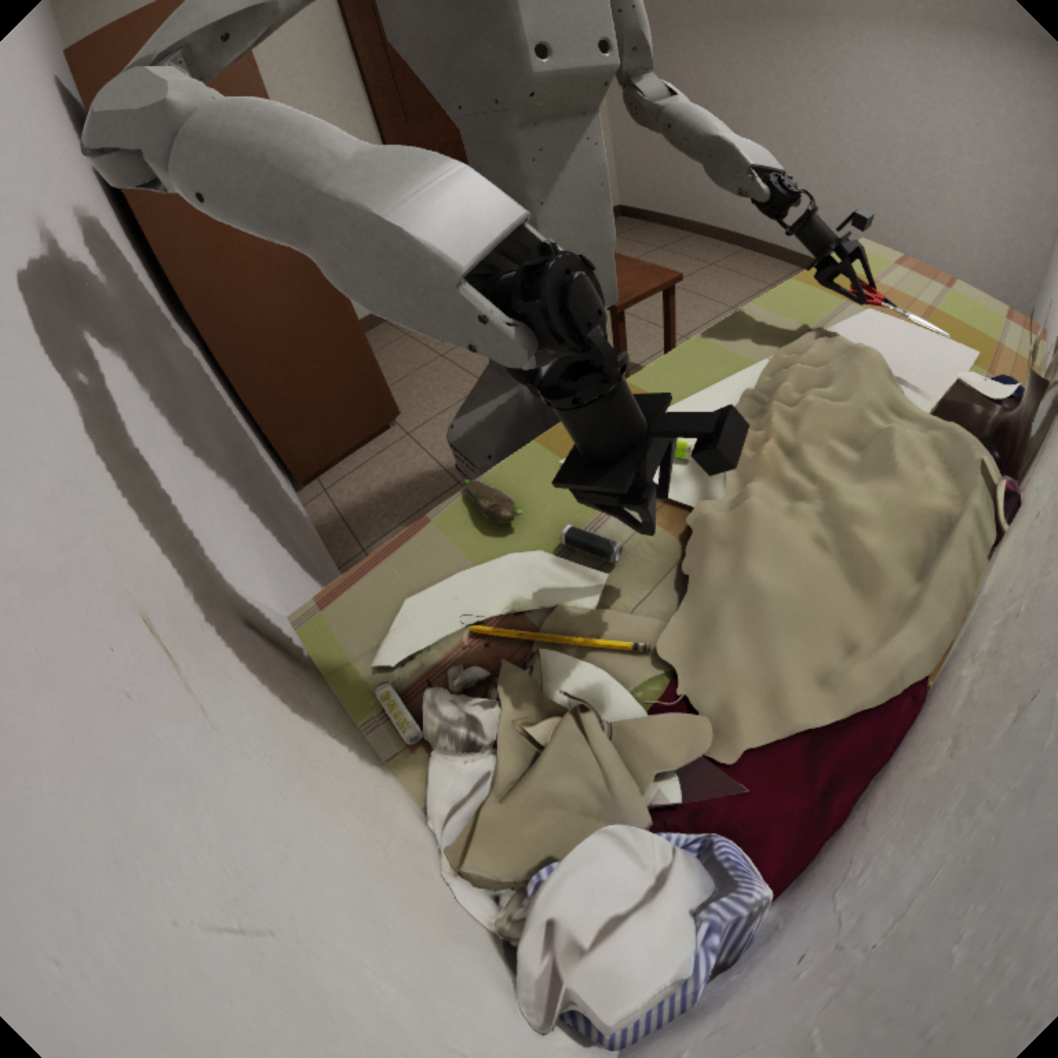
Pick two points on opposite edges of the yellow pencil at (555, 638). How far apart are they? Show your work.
Real size ~ 17.8 cm
Edge pixels: (468, 629), (650, 648)
Size in pixels = sqrt((650 - 468)**2 + (648 - 629)**2) = 183 px
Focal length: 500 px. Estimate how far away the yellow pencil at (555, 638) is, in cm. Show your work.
Distance = focal length * real size / size in pixels = 500 * 17.8 / 183 = 48.6 cm
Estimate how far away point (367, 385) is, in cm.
175.9
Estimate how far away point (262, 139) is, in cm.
22.2
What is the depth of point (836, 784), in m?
0.317
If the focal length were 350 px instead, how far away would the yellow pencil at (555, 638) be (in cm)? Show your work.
Distance = focal length * real size / size in pixels = 350 * 17.8 / 183 = 34.0 cm
